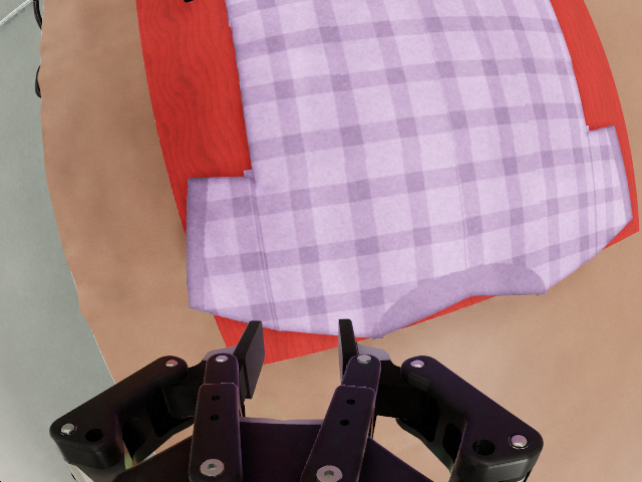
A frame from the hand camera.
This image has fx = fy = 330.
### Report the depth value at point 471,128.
The camera is 8.6 inches from point 471,128.

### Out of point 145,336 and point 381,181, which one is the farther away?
Point 145,336 is farther.

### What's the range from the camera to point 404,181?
It's about 8.8 inches away.

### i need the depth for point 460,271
The camera is 9.2 inches from point 460,271.

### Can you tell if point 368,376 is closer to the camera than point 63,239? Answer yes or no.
yes

